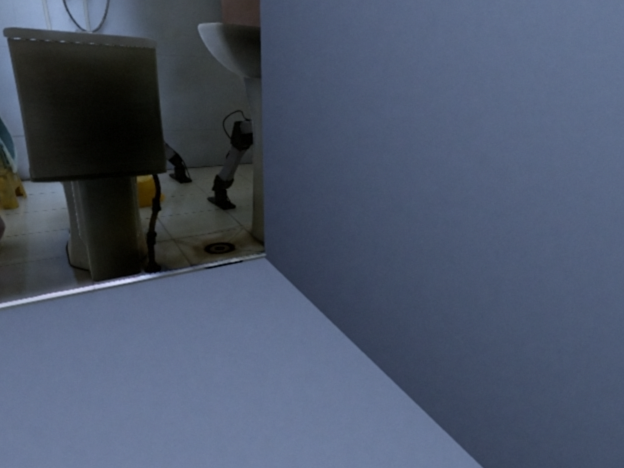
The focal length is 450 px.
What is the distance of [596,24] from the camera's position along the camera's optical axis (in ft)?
1.766

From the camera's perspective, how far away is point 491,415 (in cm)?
84.0

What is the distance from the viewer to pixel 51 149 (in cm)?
141.9

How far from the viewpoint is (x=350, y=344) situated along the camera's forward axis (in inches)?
50.55

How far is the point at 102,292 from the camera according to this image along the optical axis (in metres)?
1.580

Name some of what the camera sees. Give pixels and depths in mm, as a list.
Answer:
- toilet tank lid (110, 40): 1376 mm

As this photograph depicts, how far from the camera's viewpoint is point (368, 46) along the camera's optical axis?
999mm

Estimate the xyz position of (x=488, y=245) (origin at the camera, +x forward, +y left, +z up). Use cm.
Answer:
(77.5, -32.2, -2.0)

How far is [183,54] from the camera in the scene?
111.68 inches

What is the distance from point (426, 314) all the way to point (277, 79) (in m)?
0.911

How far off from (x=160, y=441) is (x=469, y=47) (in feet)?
3.204

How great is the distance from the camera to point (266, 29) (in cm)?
147.7

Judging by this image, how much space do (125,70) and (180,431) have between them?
3.375ft

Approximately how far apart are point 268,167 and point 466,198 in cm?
96.5

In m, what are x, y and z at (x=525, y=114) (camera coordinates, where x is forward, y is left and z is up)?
(0.660, -0.339, 0.190)

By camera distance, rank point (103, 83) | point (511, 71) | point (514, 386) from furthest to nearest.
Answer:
point (103, 83), point (514, 386), point (511, 71)

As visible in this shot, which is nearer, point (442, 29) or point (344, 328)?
point (442, 29)

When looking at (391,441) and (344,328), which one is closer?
(391,441)
